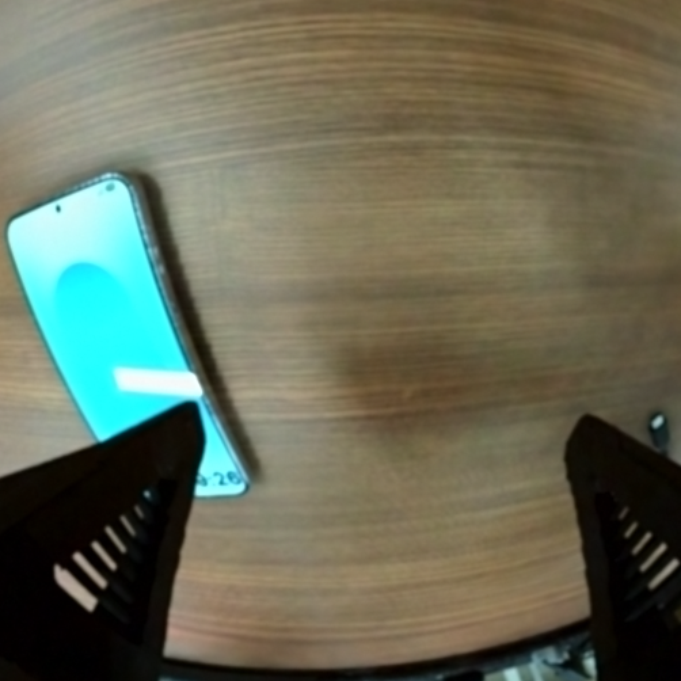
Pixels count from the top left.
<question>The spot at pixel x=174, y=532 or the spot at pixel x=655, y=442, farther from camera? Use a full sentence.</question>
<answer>Of the pair the spot at pixel x=174, y=532 and the spot at pixel x=655, y=442, the one farther out is the spot at pixel x=655, y=442.</answer>
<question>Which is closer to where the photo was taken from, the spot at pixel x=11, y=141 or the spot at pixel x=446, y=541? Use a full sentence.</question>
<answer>The nearer to the camera, of the spot at pixel x=11, y=141 and the spot at pixel x=446, y=541, is the spot at pixel x=11, y=141.</answer>
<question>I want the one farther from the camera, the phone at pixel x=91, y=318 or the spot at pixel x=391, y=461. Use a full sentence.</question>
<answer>Of the phone at pixel x=91, y=318 and the spot at pixel x=391, y=461, the one with the larger depth is the spot at pixel x=391, y=461.</answer>
